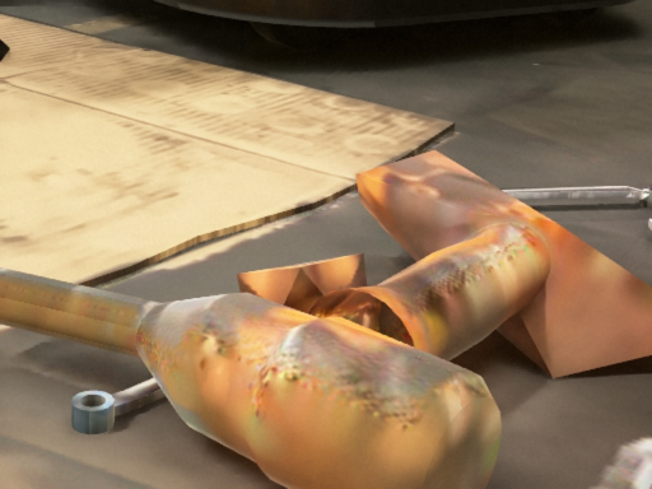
[INFO] distance the ring spanner at pixel (88, 404) to the spot at pixel (201, 117): 16.2 inches
[INFO] nearer item, the spot at pixel (125, 82) vs the ring spanner at pixel (88, 404): the ring spanner at pixel (88, 404)
[INFO] closer to viewer the spot at pixel (536, 336) vs the spot at pixel (339, 484): the spot at pixel (339, 484)
